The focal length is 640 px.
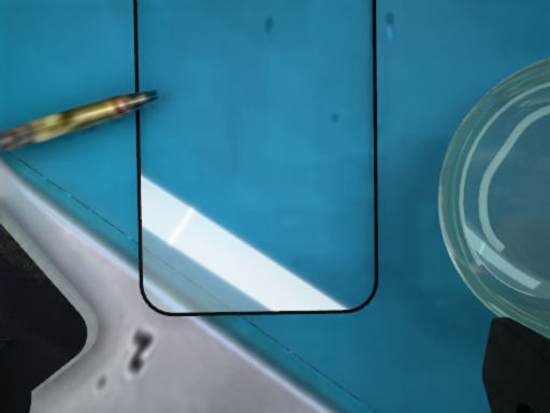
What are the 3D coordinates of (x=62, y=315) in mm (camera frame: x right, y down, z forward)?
(-61, 31, 184)

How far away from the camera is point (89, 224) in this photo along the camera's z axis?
193 millimetres

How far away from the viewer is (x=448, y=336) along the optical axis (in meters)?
0.195

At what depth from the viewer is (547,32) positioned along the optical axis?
192mm

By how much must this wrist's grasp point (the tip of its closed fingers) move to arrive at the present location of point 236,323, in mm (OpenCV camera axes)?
(-9, 9, 80)

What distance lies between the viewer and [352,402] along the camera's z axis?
0.196m

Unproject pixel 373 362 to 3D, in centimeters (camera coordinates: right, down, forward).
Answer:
(3.0, 4.7, 19.5)

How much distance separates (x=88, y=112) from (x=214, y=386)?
89mm

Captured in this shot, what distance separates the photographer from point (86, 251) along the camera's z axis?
7.60 inches

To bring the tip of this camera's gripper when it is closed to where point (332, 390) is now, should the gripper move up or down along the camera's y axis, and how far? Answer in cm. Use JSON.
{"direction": "down", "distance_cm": 3.0}

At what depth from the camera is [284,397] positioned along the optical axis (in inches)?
7.70

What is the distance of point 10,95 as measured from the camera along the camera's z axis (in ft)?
0.624

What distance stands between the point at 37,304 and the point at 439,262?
11.9 centimetres

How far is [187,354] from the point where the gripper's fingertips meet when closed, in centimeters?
8.5

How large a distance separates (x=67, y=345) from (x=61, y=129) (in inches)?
2.44

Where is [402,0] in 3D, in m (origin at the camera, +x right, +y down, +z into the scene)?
(0.038, -0.061, 0.191)

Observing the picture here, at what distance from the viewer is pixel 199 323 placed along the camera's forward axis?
194 mm

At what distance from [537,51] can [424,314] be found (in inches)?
3.38

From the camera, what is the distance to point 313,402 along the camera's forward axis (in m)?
0.196

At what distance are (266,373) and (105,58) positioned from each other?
106 mm

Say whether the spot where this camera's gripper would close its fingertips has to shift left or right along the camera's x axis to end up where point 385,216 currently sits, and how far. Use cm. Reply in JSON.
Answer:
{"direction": "right", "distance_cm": 3.6}
